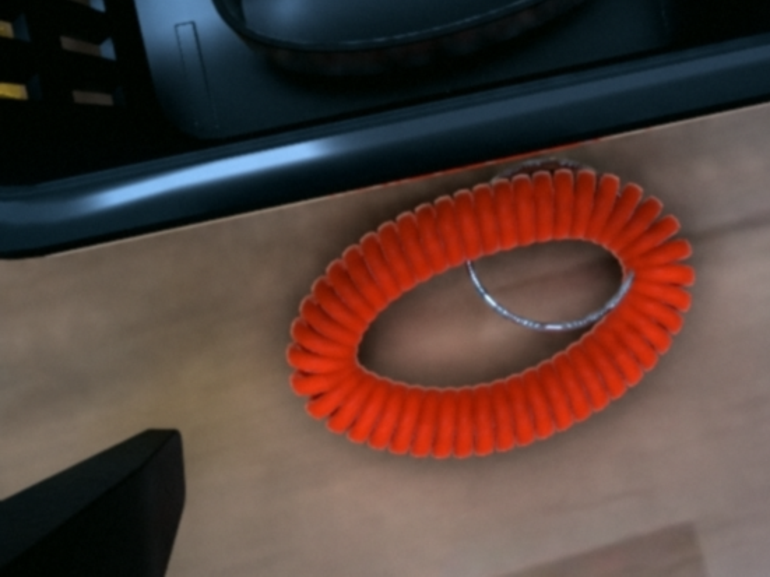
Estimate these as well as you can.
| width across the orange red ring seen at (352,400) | 3.8 cm |
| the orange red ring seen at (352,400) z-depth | 13.5 cm |
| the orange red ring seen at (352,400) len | 5.8 cm |
